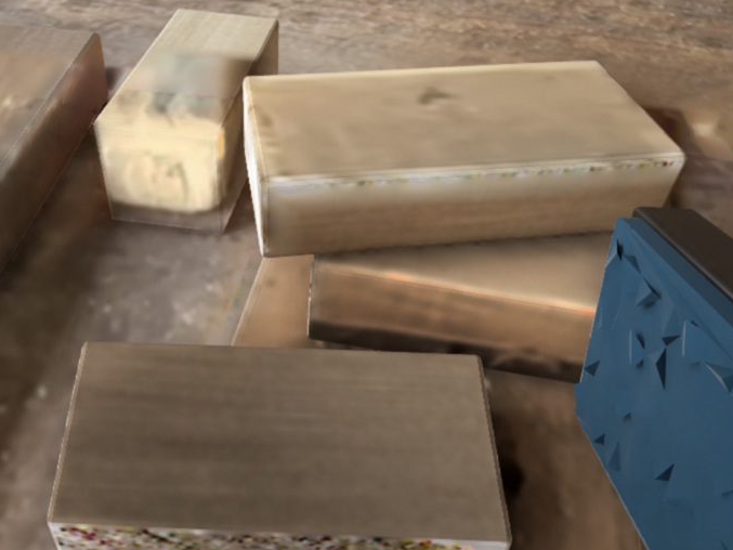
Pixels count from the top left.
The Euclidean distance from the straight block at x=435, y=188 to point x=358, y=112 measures 15 mm.
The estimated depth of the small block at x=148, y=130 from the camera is 130 mm.
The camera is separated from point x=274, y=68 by 162 mm.
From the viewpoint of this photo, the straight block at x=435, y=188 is 94 mm away.
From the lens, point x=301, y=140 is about 94 mm away.
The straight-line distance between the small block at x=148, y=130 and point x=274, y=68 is 41 mm.
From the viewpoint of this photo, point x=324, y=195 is 91 mm away.
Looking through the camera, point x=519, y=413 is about 103 mm away.
